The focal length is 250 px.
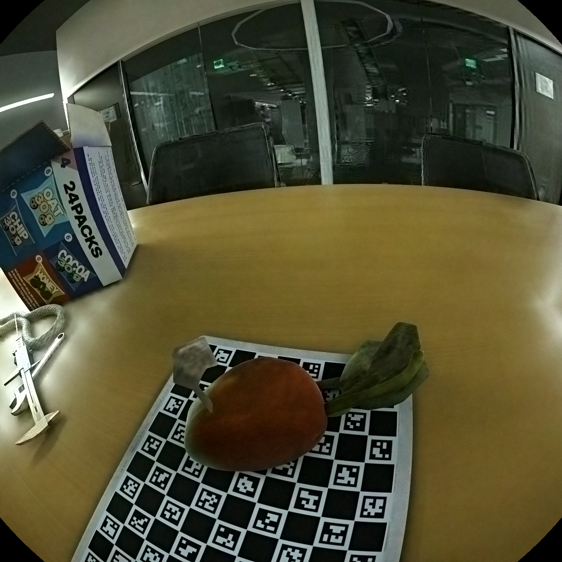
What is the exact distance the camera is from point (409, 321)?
0.225m

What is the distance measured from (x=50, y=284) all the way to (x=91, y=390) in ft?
0.838

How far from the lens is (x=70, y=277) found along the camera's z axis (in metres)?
0.322

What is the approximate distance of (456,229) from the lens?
0.369 m

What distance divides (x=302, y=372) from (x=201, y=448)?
0.067 m

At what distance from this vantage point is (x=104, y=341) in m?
0.254

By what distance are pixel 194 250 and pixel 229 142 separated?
0.516 meters

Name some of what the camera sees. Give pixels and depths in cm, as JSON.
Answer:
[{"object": "silver calipers", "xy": [44, 421], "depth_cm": 14.8}, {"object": "cardboard snack box", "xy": [46, 246], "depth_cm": 28.1}]

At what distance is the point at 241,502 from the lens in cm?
11.3

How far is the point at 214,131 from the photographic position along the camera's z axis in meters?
0.743

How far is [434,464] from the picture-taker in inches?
4.53

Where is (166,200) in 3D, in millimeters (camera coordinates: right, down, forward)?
(-412, -288, 816)

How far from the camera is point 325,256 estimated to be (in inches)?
13.57

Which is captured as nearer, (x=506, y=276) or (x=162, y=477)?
(x=162, y=477)

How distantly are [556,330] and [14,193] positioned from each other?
0.753 meters

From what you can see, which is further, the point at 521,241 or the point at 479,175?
the point at 479,175

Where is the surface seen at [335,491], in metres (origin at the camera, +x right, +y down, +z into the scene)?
(0.033, 0.127, 0.113)

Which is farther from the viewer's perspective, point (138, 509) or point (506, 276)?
point (506, 276)
